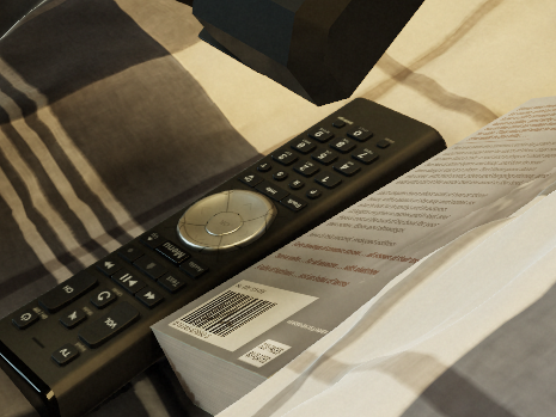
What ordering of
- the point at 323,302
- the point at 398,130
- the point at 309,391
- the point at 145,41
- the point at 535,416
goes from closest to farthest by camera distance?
the point at 535,416 → the point at 309,391 → the point at 323,302 → the point at 398,130 → the point at 145,41

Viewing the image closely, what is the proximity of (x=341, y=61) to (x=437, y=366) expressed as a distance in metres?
0.097

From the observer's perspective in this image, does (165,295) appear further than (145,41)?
No

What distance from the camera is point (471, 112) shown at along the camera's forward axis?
43.5 centimetres

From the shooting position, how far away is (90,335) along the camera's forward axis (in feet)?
1.169

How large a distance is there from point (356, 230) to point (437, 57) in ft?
0.492

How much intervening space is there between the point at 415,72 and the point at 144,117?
120 millimetres

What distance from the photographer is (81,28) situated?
51.2 centimetres

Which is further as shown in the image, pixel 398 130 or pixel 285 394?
pixel 398 130

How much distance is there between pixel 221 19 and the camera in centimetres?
25.0

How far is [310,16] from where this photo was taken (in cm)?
23.2

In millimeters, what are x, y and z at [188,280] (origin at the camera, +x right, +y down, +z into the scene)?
(-31, 25, 374)

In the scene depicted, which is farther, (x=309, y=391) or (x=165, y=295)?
(x=165, y=295)

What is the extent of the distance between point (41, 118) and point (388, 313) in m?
0.269

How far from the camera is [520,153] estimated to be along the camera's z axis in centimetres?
34.7

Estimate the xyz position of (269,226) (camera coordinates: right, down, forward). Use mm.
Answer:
(-3, 6, 391)

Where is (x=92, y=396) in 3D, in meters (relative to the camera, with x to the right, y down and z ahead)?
(-0.060, 0.061, 0.352)

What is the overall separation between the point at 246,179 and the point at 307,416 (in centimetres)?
24.2

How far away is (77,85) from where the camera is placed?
47.5 cm

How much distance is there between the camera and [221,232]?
15.46 inches

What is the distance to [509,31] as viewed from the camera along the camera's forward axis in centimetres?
46.8

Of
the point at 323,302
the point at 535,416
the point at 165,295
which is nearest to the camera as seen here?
the point at 535,416

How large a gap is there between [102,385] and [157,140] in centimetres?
13.5
